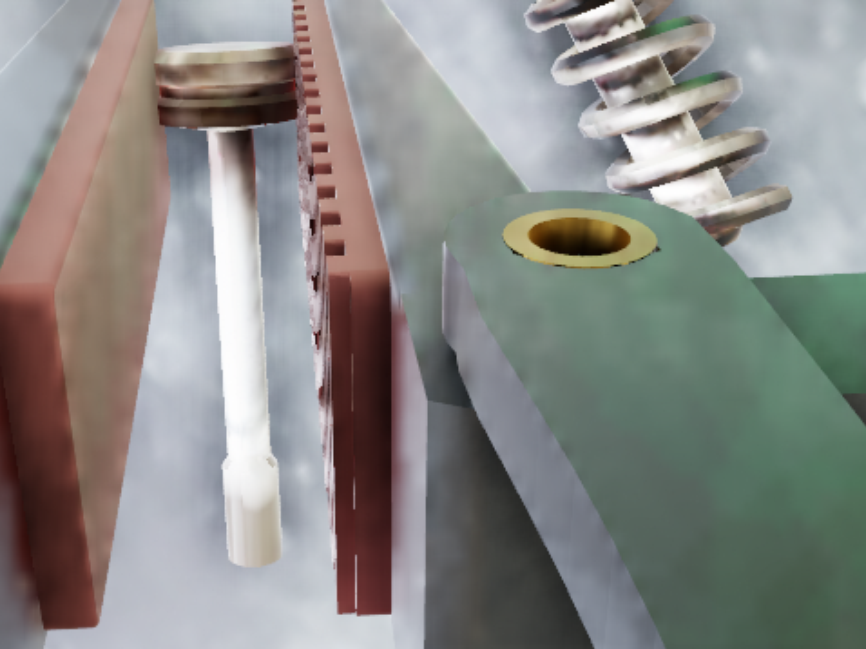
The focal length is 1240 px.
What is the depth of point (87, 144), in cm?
8.0
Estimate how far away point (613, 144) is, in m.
0.143
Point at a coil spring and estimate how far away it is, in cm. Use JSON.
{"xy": [698, 185], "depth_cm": 13.0}
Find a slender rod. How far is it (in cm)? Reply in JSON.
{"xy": [214, 87], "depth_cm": 11.7}
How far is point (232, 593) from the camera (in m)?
0.142
